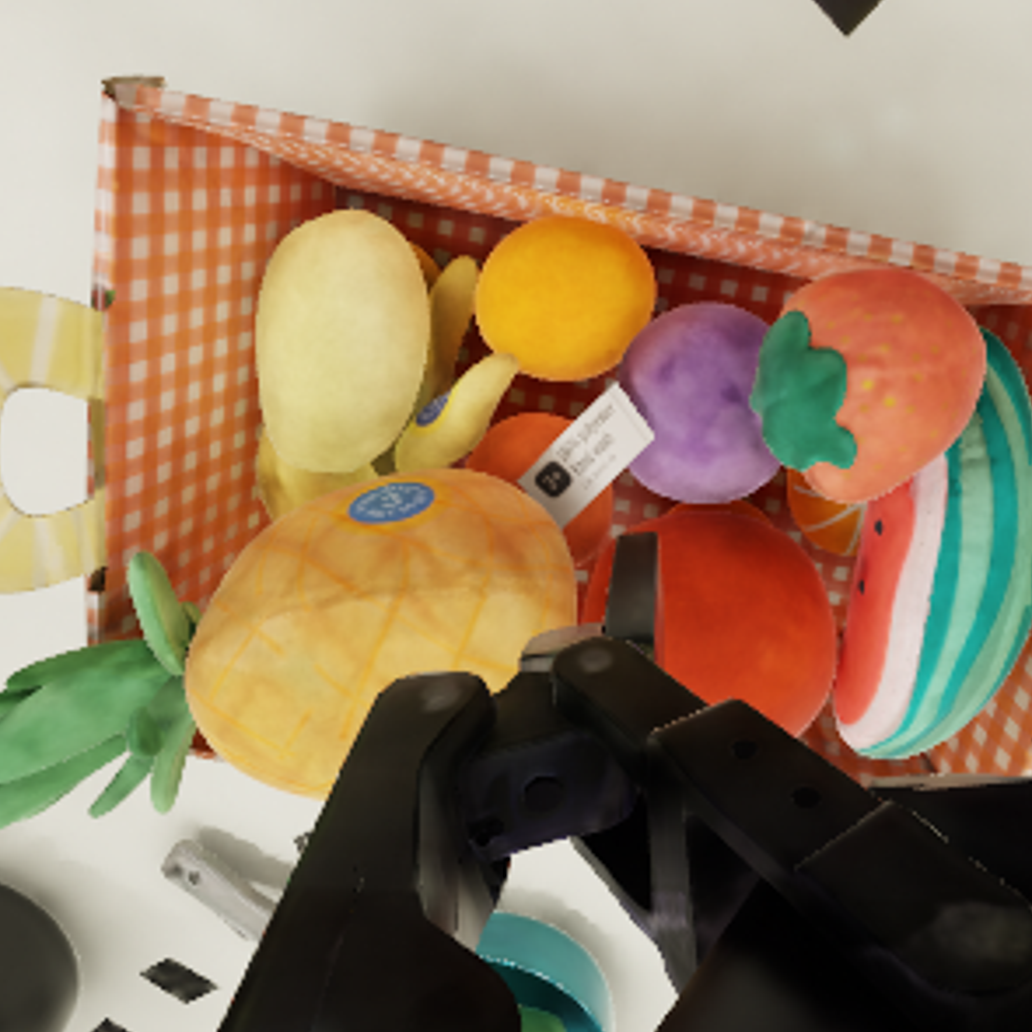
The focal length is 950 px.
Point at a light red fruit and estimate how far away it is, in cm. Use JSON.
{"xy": [872, 362], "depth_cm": 20.7}
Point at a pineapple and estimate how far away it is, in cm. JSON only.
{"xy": [292, 673], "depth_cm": 22.0}
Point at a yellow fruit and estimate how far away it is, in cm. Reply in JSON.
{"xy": [393, 407], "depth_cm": 27.4}
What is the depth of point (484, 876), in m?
0.110
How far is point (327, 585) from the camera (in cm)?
22.6
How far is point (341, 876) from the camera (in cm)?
8.5
